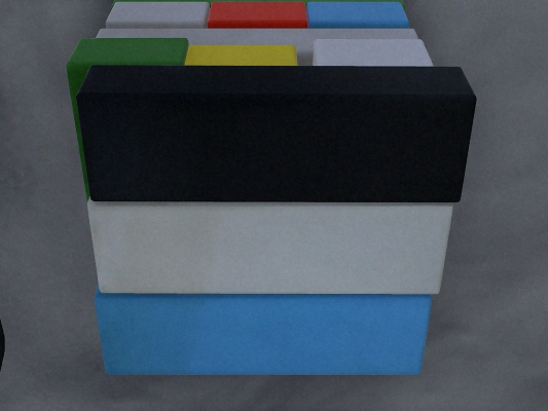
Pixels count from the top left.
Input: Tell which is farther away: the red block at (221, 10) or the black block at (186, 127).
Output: the red block
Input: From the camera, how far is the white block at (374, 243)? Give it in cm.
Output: 11.3 cm
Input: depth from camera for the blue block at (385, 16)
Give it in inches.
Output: 5.1 in
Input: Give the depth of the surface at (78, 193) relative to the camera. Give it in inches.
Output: 6.7 in
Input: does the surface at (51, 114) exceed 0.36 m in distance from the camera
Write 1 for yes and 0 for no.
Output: 0
